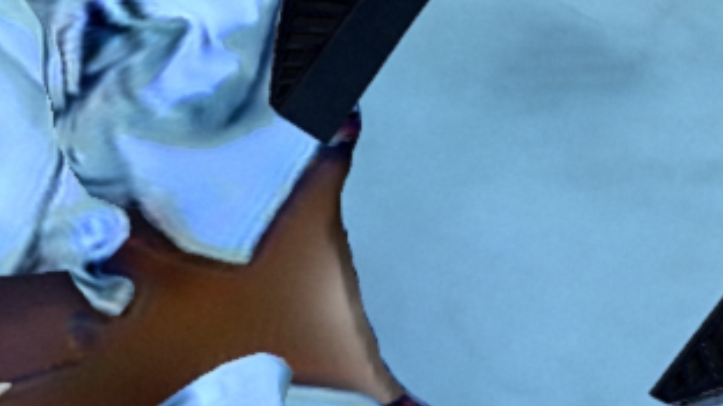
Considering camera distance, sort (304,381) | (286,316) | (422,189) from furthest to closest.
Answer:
(422,189)
(286,316)
(304,381)

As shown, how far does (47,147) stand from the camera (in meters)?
0.544

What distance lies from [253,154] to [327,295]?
0.355 feet

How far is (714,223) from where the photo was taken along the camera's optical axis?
0.531m

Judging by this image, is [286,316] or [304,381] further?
[286,316]

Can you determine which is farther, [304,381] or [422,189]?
[422,189]

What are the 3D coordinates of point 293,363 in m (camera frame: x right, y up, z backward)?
(-0.032, -0.075, -0.499)

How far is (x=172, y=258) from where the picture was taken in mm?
566

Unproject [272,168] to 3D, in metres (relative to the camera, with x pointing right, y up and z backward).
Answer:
(-0.050, 0.020, -0.600)

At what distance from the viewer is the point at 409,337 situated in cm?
49.0

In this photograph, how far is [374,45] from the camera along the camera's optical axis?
0.267 meters

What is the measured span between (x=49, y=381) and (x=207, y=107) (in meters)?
0.186

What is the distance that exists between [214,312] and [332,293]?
0.196ft

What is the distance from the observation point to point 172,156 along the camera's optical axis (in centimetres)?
59.6

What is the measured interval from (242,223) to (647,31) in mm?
274

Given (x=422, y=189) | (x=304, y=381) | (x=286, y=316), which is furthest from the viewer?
(x=422, y=189)

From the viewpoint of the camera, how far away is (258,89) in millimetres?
632

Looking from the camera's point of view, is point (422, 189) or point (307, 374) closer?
point (307, 374)

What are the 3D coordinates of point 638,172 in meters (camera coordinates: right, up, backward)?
(0.152, 0.017, -0.569)

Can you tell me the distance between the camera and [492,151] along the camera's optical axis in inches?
23.40

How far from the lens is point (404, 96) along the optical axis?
2.075 feet

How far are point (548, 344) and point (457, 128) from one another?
6.51 inches

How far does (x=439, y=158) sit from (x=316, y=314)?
12.4 centimetres
